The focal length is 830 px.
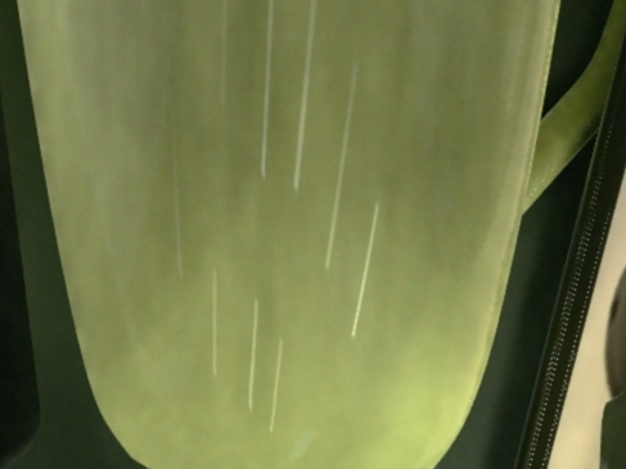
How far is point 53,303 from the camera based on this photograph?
16.2cm

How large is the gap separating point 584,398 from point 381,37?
96 millimetres

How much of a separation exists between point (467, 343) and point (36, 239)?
0.274ft

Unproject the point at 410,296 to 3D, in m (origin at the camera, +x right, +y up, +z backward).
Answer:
(0.012, -0.008, -0.106)

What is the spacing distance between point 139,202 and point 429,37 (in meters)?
0.039

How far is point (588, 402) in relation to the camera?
15.9cm

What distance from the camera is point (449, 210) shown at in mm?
103

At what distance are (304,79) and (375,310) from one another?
0.103 ft

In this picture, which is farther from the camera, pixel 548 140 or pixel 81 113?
pixel 548 140

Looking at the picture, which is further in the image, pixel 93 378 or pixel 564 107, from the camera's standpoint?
pixel 564 107

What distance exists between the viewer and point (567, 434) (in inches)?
6.14

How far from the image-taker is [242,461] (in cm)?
11.4

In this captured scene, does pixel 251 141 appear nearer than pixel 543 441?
Yes

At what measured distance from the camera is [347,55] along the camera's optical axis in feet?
0.295

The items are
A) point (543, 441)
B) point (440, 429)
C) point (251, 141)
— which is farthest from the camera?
point (543, 441)

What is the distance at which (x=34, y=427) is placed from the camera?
2.1cm

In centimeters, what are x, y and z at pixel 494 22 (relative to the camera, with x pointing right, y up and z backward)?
(2.1, 2.5, -9.6)

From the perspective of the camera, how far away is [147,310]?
10.8cm

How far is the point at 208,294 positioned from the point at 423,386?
33 millimetres

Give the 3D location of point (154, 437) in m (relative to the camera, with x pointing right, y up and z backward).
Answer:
(-0.023, -0.030, -0.121)

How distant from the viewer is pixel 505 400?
0.181 m

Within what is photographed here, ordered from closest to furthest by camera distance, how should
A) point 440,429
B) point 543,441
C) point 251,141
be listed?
1. point 251,141
2. point 440,429
3. point 543,441
